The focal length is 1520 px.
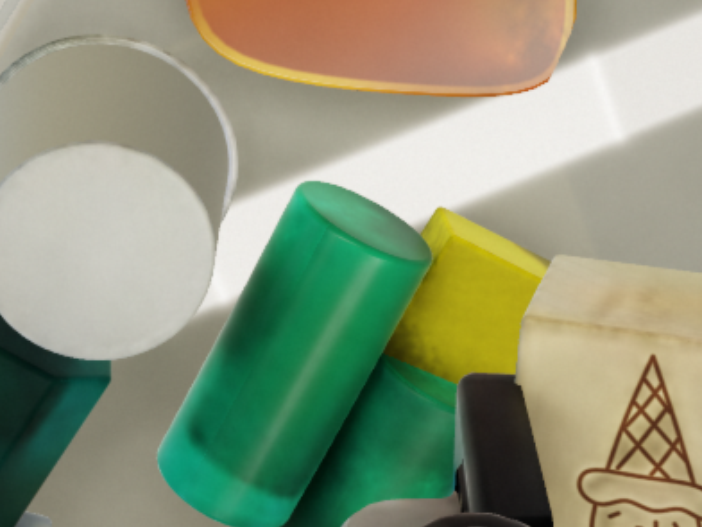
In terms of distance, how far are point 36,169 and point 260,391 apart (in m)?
0.066

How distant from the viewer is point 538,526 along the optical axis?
134mm

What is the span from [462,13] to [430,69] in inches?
0.47

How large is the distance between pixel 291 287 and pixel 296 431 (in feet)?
0.091

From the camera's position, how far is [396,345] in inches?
11.66

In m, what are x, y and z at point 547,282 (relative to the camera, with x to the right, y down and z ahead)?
(0.023, 0.002, 0.174)

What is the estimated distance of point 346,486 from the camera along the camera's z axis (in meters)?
0.298

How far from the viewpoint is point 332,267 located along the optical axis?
0.898 feet

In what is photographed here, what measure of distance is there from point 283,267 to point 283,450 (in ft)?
0.115

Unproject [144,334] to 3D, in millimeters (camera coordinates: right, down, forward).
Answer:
(-34, 12, 251)

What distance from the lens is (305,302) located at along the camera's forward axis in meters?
0.276

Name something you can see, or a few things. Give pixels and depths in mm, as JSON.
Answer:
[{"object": "small white cup", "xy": [124, 273], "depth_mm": 246}, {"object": "green cylinder", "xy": [314, 257], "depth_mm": 275}, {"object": "wooden picture cube", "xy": [681, 472], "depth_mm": 160}]

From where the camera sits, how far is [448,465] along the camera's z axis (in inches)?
11.64

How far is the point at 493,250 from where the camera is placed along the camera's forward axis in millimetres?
294

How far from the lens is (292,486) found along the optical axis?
0.958 feet
